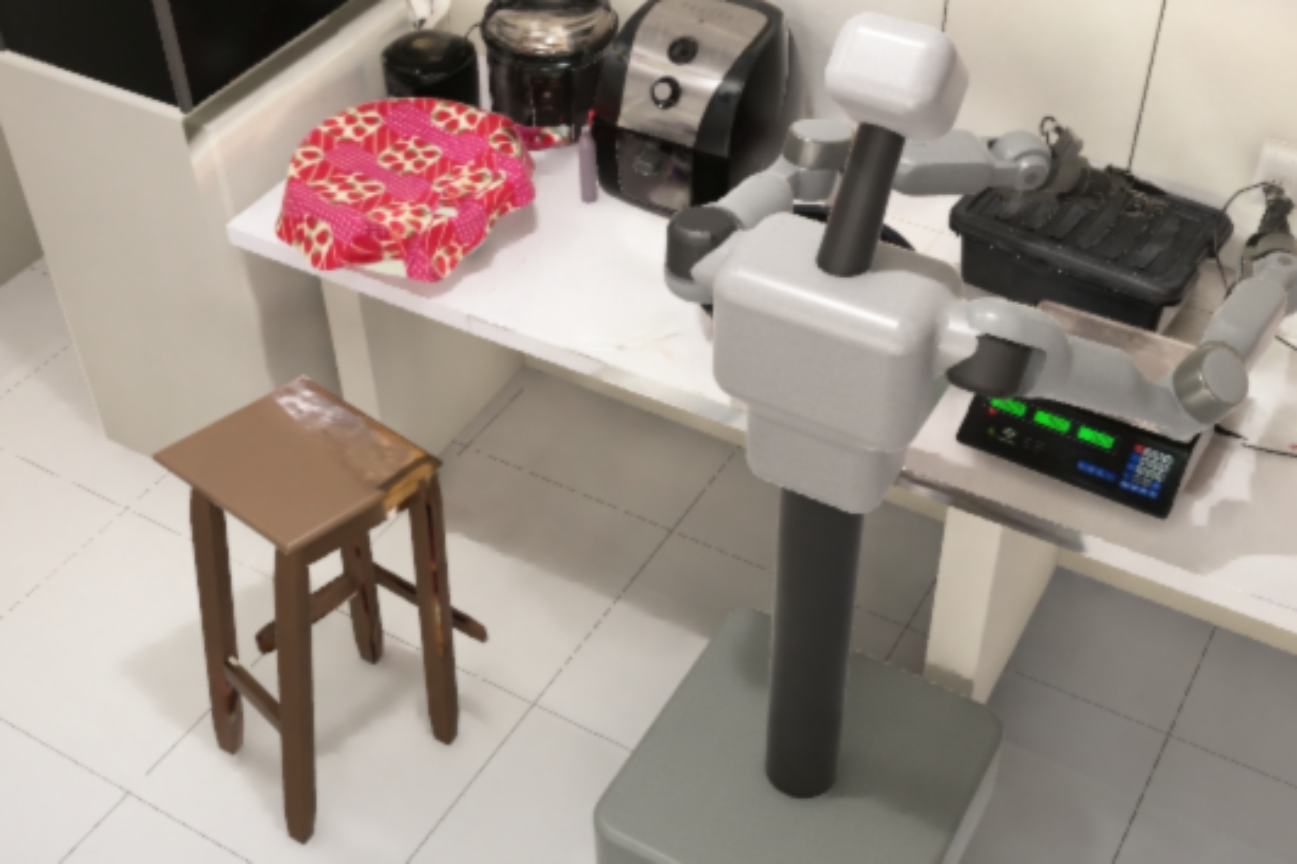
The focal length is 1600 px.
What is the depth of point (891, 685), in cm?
297.0
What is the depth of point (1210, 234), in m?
2.690
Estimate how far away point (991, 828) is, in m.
3.024
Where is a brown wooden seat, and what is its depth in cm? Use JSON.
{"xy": [334, 468], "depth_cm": 272.5}
